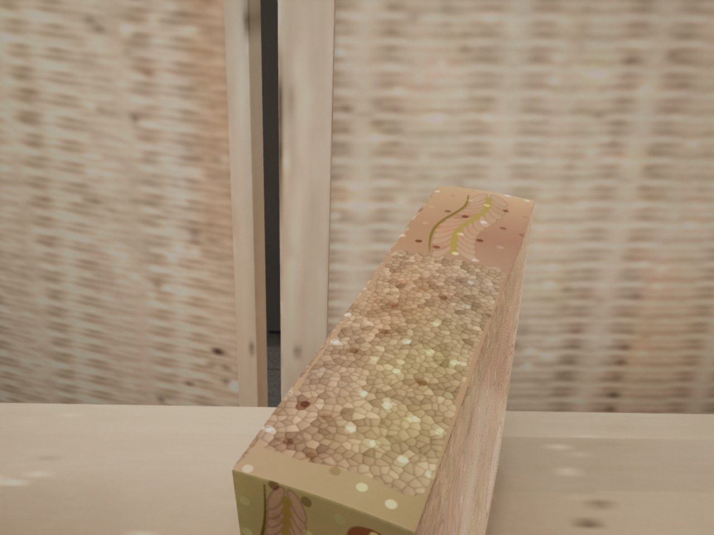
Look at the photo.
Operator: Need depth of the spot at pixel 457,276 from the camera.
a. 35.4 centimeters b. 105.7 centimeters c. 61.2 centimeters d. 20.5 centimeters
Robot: d.
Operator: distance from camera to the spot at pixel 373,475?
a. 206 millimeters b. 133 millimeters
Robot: b.
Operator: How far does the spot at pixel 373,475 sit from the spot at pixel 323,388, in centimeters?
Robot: 2.8 centimeters
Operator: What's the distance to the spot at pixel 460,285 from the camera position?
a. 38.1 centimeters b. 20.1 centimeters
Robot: b.
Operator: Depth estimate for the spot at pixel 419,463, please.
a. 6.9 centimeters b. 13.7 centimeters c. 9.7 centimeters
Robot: b.
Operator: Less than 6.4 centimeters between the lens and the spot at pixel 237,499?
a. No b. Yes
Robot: a.
